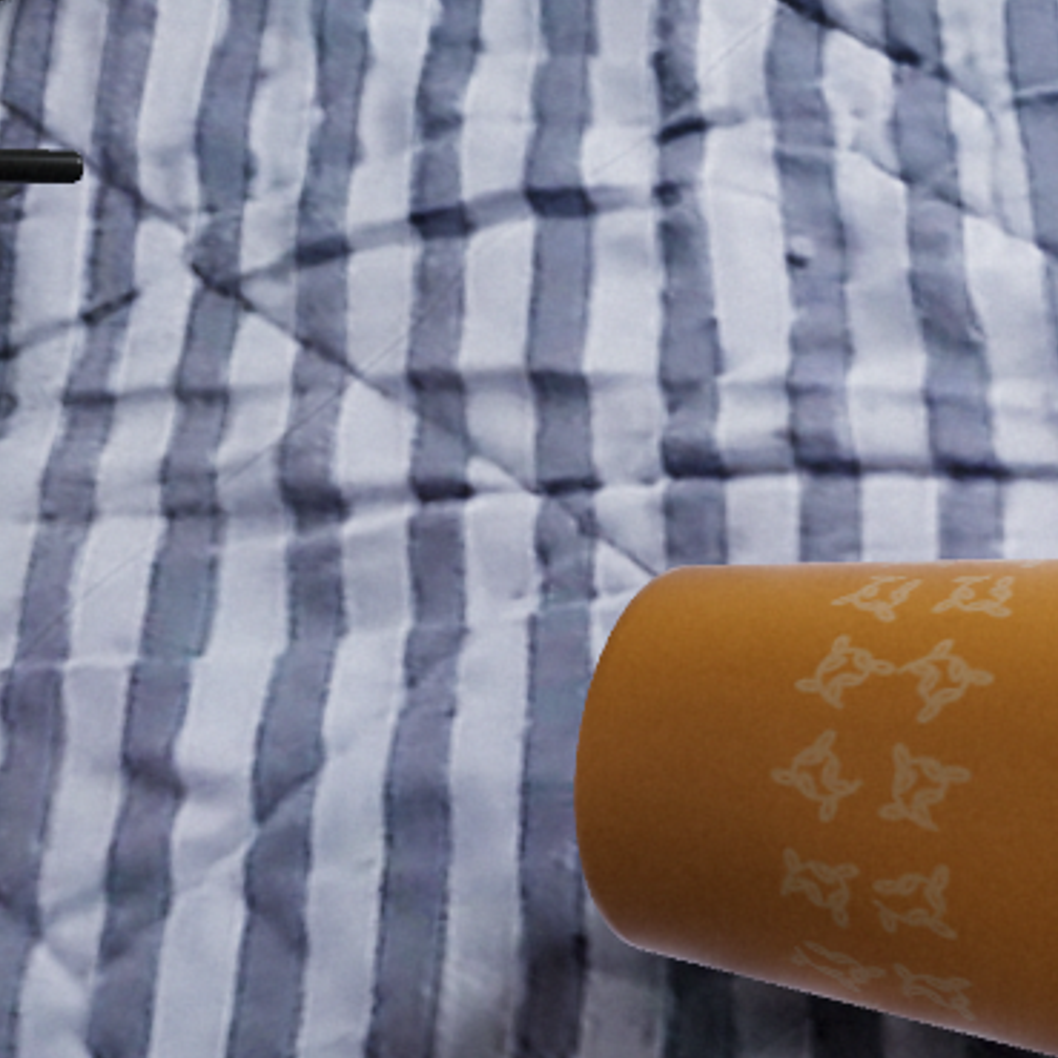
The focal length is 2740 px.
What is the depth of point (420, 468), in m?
0.444
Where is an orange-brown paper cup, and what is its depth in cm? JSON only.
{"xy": [852, 732], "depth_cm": 33.2}
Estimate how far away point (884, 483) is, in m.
0.424
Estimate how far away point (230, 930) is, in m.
0.405
